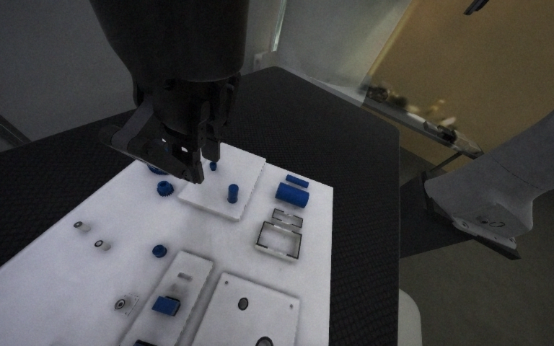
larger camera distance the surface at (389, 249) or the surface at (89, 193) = surface at (389, 249)
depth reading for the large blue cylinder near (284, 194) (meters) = 0.297
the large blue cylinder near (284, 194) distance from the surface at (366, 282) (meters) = 0.198
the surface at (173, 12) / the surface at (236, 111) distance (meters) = 0.435
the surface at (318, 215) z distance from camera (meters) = 0.319
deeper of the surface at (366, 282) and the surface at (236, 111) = surface at (236, 111)
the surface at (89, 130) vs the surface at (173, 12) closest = surface at (173, 12)
